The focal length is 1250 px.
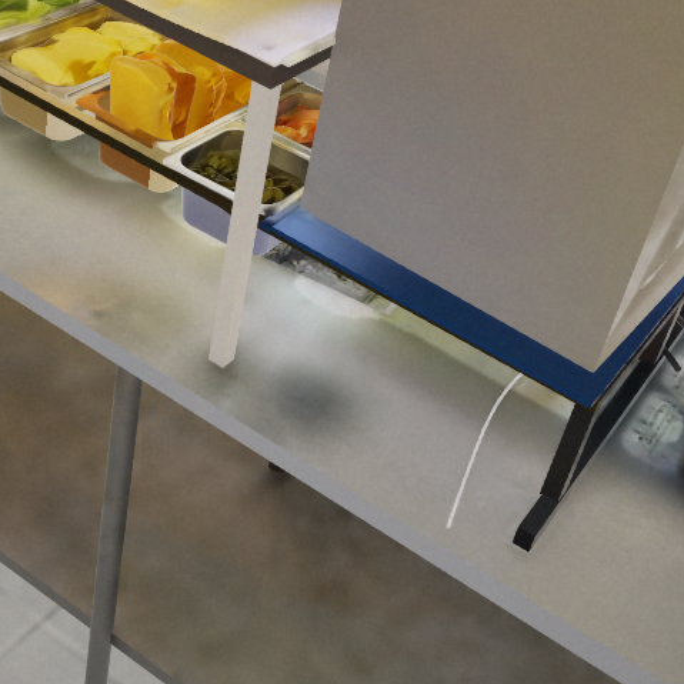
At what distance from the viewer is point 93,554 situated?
2.294 m

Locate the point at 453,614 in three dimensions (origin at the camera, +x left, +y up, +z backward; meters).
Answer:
(-0.206, -0.503, -2.341)

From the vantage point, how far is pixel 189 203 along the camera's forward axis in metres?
1.704

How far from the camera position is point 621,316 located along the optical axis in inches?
56.95

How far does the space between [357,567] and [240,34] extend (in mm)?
1243

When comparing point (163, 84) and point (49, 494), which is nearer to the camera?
point (163, 84)

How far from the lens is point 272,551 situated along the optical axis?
2375 mm

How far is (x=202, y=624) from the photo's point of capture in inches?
87.51

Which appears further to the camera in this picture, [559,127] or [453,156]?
[453,156]

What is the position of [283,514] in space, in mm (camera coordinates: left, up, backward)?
(114, -335, -2451)

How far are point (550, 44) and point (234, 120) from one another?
0.636 metres

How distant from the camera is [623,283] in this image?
1392mm

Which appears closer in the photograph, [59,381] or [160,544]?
[160,544]

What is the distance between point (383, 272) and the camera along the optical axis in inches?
62.01

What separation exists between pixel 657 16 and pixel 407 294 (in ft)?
1.556

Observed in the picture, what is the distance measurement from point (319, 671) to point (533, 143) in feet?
3.807

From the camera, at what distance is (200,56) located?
179.1 centimetres
